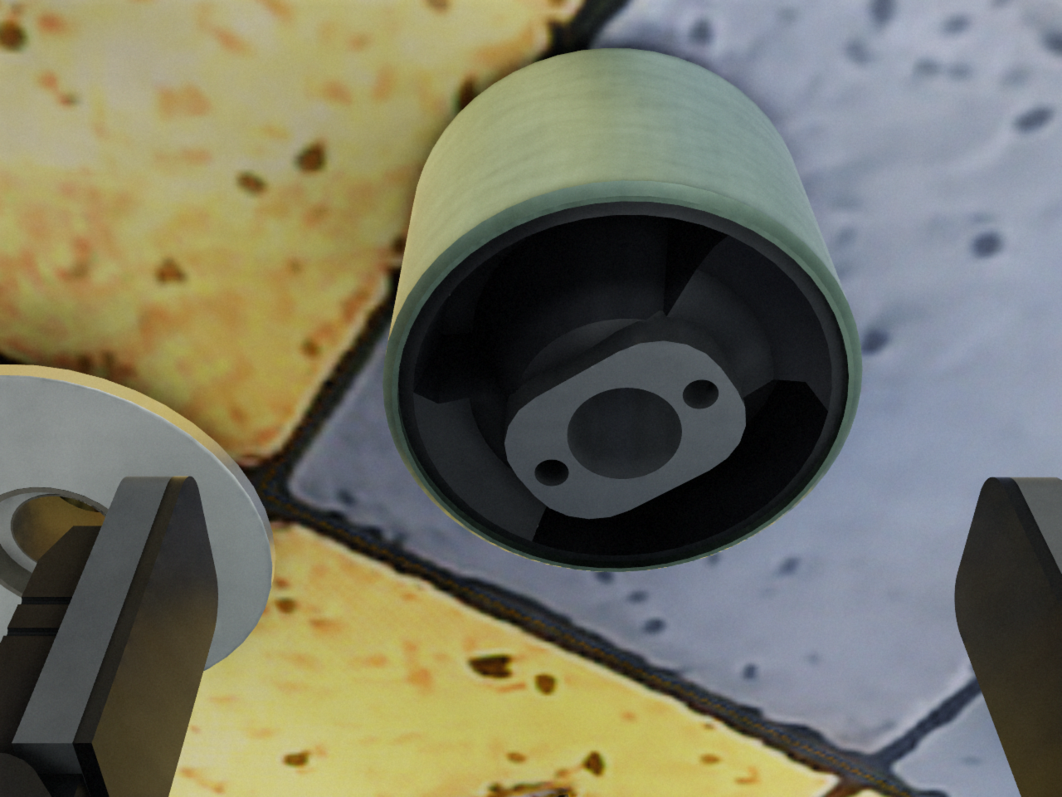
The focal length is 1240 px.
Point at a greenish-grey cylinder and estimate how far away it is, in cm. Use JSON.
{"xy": [597, 229], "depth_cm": 16.0}
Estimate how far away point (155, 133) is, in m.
0.195
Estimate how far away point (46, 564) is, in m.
0.125
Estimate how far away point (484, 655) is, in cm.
26.4
